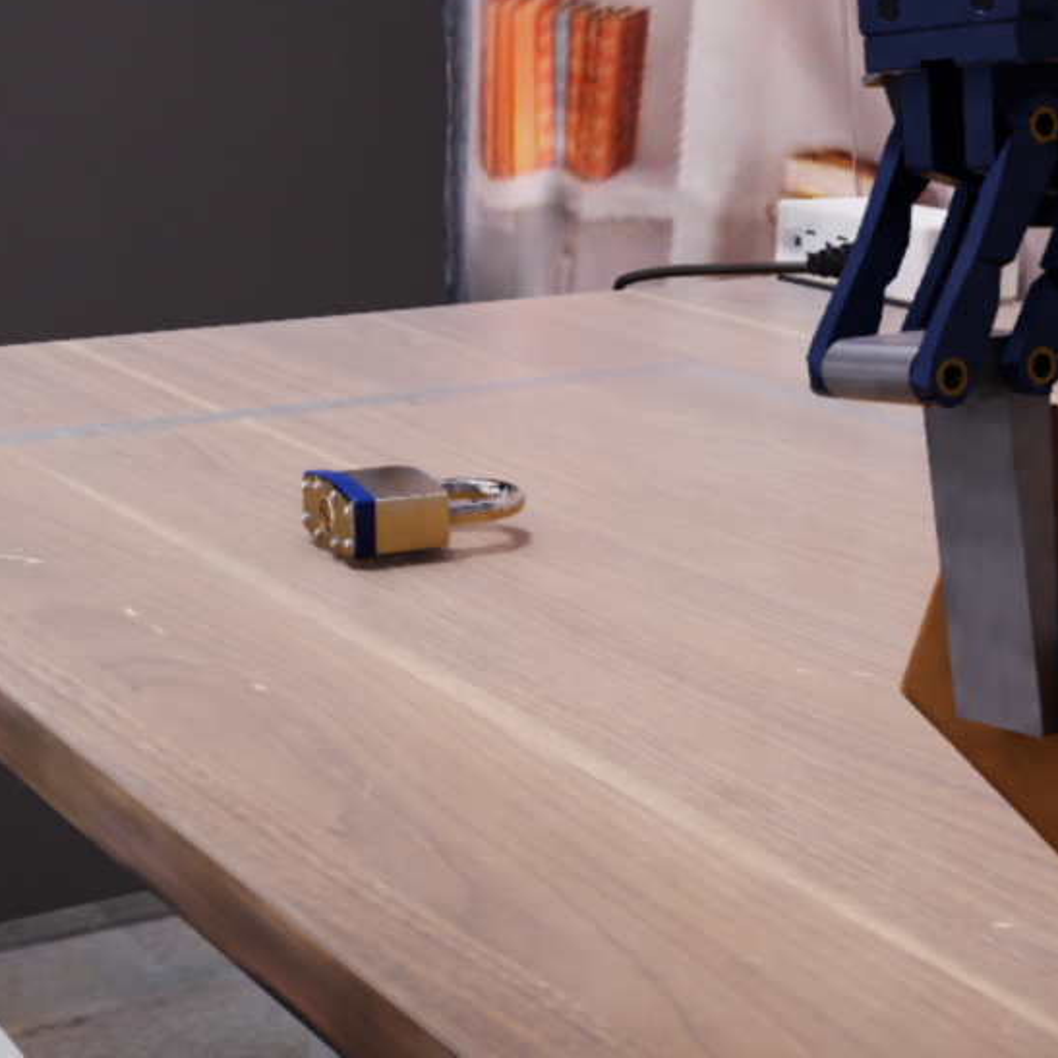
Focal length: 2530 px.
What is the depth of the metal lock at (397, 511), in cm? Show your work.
True size ≈ 8.0 cm
Edges: (301, 517), (524, 505)
Size in the image = √((524 − 301)² + (517 − 505)²) = 223 px
Depth = focal length × true size / size in the image = 2530 × 8.0 / 223 = 90.8 cm
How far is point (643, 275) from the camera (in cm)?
147.0
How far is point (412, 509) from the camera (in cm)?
87.5
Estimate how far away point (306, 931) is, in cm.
57.2
